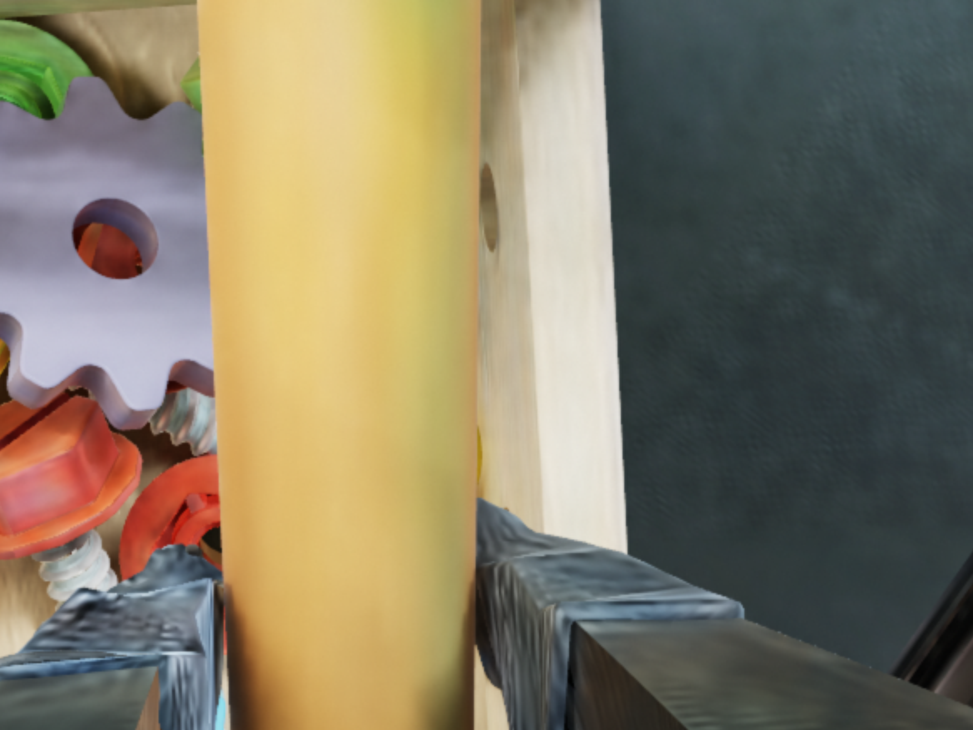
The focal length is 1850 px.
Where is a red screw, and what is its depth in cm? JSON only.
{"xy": [7, 496], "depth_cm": 28.6}
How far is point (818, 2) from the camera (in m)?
0.328
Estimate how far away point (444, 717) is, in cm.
13.9
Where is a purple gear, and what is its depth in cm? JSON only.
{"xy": [144, 162], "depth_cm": 28.5}
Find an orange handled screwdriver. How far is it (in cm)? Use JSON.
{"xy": [289, 104], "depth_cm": 12.0}
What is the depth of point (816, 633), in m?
0.345
